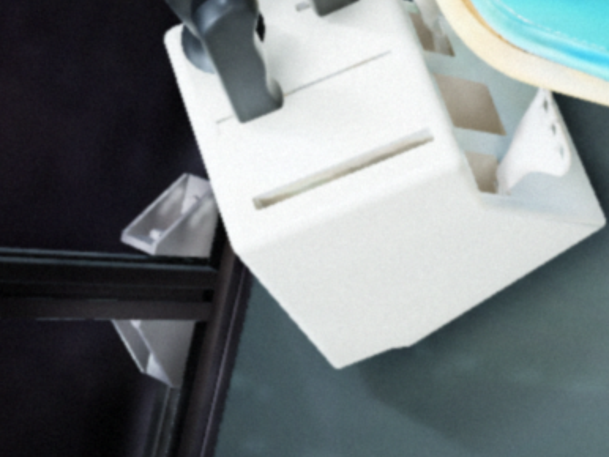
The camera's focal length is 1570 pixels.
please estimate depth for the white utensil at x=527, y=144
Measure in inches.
It's roughly 17.1 in from the lens.
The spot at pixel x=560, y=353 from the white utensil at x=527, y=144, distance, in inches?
I get 3.8 in.
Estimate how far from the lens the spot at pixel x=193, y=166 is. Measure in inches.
Maybe 23.9 in.
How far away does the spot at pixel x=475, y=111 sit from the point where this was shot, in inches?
Maybe 19.5 in.
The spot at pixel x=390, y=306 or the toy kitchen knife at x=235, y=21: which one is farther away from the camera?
The spot at pixel x=390, y=306, I'd say.
